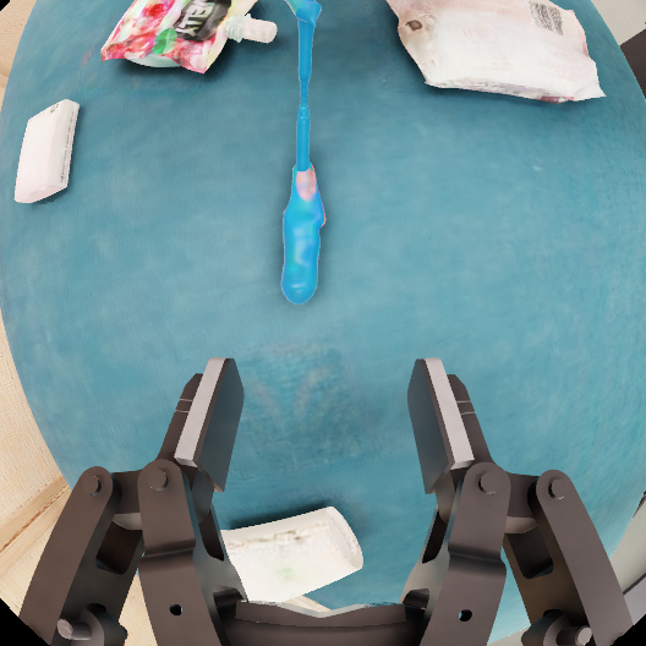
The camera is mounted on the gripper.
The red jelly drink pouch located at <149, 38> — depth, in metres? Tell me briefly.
0.113 meters or so.
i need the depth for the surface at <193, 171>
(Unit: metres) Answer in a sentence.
Its depth is about 0.157 meters.
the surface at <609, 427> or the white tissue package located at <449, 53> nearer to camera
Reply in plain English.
The white tissue package located at <449, 53>, by the look of it.
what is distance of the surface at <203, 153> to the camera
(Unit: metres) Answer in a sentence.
The camera is 0.154 meters from the surface at <203, 153>.
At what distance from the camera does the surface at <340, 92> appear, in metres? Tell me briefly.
0.146 meters or so.
